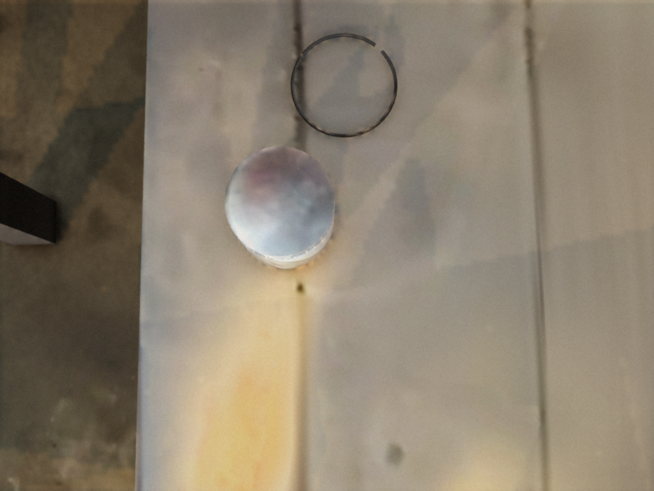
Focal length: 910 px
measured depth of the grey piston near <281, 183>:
0.435 m
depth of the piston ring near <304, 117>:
0.511 m
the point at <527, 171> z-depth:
0.511 m
